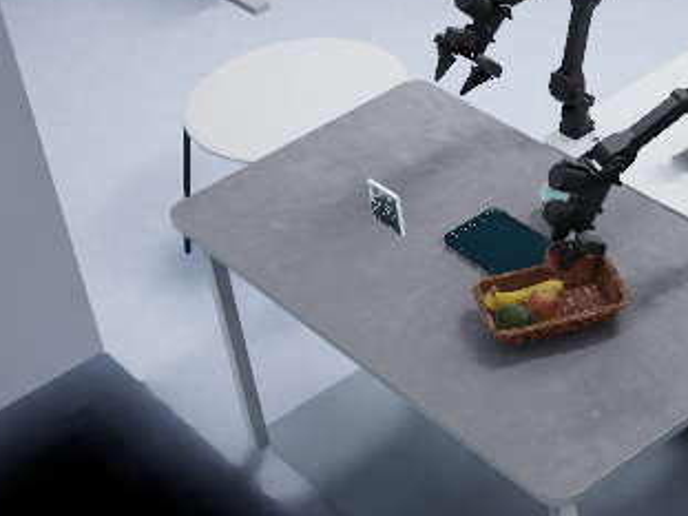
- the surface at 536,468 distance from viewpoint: 3.4 meters
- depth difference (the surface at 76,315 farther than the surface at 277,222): 0.8 meters
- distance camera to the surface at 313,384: 4.9 meters
